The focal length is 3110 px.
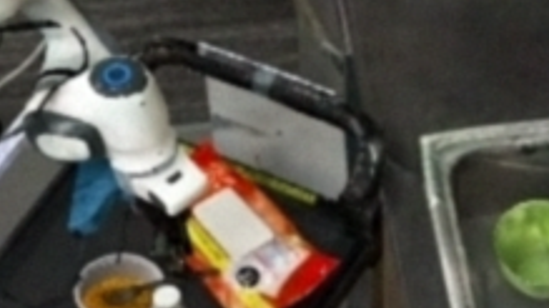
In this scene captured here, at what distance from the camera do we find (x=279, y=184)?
4.165 metres

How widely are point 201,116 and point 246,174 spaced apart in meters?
1.213

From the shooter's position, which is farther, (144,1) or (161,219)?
(144,1)

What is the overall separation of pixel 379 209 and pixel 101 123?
0.488 m

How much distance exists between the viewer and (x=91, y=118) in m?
3.754

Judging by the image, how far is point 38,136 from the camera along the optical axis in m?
3.784

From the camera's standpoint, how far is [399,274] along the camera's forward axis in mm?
4049

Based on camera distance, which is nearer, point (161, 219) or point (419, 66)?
point (161, 219)

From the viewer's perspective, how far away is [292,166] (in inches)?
169.64

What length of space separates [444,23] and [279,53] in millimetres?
1172

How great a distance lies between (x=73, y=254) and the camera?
4117mm

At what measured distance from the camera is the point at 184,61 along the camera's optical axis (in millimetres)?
4204

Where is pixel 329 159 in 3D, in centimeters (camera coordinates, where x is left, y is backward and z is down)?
(-7.5, -425.6, 0.7)

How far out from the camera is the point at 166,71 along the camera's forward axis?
17.923 ft

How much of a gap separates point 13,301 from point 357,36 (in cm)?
71.8

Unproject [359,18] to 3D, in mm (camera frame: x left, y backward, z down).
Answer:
(-119, -4346, -189)
